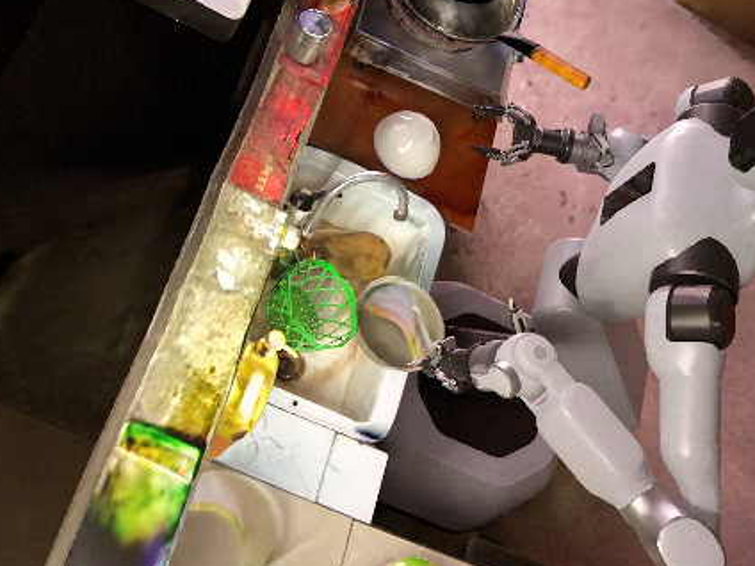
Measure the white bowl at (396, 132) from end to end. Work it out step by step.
Actual size ≈ 13.5 cm
Opposite edges: (406, 110), (406, 177)
Size in the image = 177 − 110 = 67 px
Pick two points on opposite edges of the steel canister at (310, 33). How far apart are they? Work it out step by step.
Actual size ≈ 8.5 cm
Opposite edges: (297, 60), (321, 12)
Size in the image = √((321 − 297)² + (60 − 12)²) = 54 px
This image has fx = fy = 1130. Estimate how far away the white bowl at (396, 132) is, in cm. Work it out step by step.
Depth = focal length × actual size / size in the image = 1130 × 13.5 / 67 = 227.7 cm
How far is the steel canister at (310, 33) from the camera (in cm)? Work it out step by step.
Depth = focal length × actual size / size in the image = 1130 × 8.5 / 54 = 177.9 cm
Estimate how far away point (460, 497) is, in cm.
251.4
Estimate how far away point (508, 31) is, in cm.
226.7
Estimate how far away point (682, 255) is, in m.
1.72
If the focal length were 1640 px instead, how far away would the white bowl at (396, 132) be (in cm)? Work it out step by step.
Depth = focal length × actual size / size in the image = 1640 × 13.5 / 67 = 330.4 cm
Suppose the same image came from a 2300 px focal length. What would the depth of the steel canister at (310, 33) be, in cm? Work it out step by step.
Depth = focal length × actual size / size in the image = 2300 × 8.5 / 54 = 362.0 cm
